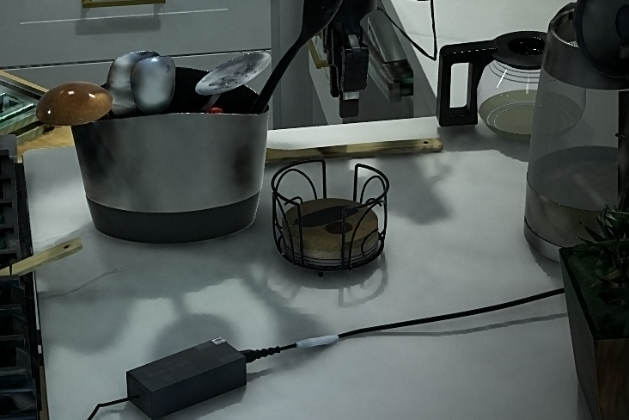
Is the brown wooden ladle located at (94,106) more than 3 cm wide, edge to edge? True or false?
true
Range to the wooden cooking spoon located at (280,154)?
270 cm
